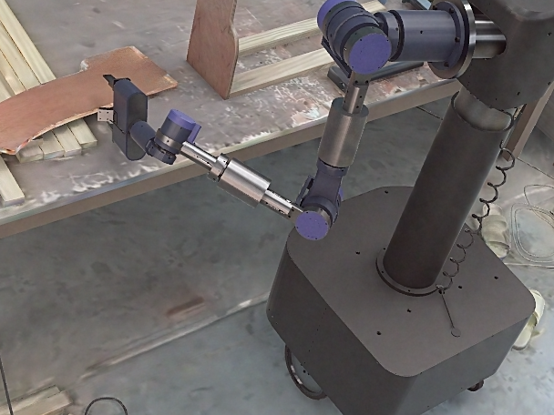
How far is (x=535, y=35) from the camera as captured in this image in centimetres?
211.1

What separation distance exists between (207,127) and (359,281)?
23.72 inches

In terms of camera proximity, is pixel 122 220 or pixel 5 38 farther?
pixel 122 220

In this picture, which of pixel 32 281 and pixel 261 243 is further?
pixel 261 243

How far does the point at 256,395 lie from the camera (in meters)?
2.921

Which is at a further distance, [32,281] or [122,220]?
[122,220]

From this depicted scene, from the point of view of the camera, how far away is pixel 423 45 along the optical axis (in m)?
2.062

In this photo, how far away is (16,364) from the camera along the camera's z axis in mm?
2828

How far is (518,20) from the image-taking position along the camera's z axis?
2.079 m

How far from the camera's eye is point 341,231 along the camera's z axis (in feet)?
9.418

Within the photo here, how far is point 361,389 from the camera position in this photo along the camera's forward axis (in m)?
2.667

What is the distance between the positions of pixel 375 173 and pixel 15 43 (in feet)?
5.107

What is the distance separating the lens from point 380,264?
2796mm

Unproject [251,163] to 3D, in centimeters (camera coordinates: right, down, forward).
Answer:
(-8.9, -15.3, 361.7)

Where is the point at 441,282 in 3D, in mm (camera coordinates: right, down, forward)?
(453, 207, 2796)

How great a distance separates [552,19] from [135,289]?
5.067 ft

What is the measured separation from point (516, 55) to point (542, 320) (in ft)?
4.802

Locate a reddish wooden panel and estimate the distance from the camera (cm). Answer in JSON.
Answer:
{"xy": [61, 100], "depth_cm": 237.6}
